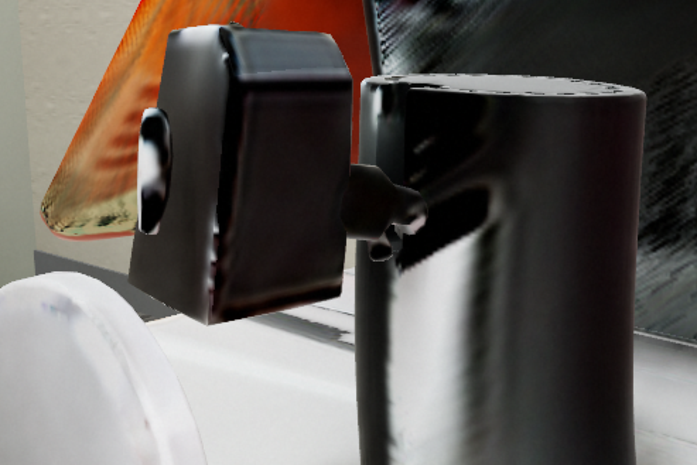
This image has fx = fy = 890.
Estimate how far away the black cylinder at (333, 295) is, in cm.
12.4
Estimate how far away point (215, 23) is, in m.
0.30
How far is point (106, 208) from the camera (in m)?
0.35
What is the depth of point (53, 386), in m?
0.10
